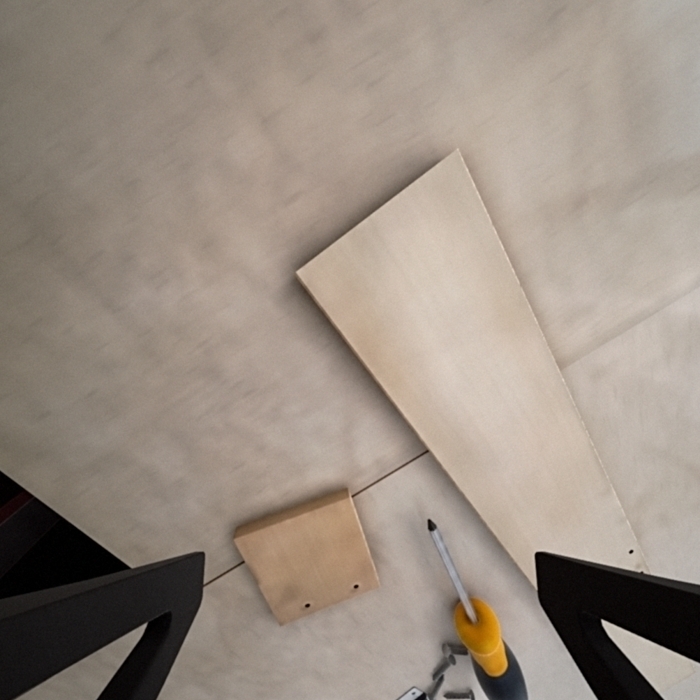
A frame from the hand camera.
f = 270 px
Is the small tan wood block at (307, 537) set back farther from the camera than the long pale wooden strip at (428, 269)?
yes

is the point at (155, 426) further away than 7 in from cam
no

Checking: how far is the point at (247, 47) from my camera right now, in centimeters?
10.0 cm

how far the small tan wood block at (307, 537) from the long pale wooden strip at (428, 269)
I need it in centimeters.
15.9 cm

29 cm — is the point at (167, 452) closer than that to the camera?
yes

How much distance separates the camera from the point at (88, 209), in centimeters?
10.4 cm

